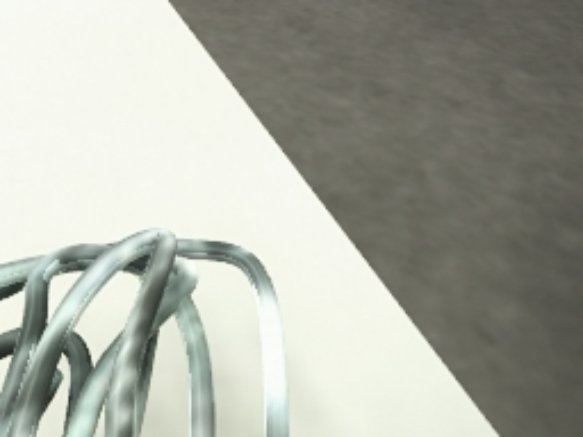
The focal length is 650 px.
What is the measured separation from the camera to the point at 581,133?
1732 millimetres

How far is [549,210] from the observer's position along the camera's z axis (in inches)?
59.80

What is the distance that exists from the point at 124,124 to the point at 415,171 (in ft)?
4.004

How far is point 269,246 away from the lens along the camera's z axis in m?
0.338

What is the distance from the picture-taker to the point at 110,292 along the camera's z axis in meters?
0.303

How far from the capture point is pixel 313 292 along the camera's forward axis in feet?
1.056

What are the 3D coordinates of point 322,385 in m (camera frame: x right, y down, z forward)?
(0.011, 0.069, 0.288)

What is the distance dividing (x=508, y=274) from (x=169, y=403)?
3.908ft

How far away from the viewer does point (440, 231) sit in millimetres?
1431

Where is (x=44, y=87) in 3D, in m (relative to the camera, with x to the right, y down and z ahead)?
(-0.164, -0.087, 0.408)

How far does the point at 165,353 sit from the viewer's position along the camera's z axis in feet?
0.937

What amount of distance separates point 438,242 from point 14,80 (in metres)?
1.109

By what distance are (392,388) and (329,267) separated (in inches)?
2.60

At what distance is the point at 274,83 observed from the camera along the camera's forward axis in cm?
174.1

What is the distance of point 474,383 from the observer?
46.84 inches

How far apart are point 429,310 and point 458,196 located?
1.092 feet

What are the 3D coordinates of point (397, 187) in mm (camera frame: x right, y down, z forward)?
(219, -72, 1508)
